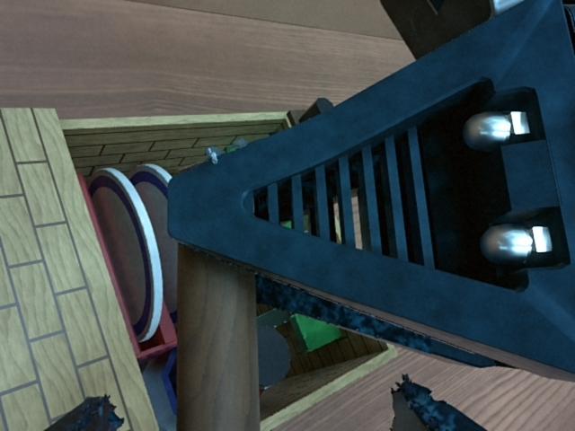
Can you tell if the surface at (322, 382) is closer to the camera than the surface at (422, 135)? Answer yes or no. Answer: no
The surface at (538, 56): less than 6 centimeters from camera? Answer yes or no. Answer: no
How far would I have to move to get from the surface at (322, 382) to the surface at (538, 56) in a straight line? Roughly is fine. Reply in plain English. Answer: roughly 24 centimeters
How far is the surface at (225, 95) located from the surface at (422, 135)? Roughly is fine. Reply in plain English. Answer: approx 44 centimeters
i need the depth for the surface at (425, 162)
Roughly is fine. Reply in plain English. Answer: Its depth is about 10 centimeters.
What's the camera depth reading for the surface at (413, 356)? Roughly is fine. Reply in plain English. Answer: Somewhere near 51 centimeters.
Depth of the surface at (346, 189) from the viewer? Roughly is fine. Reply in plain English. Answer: Approximately 9 centimeters.
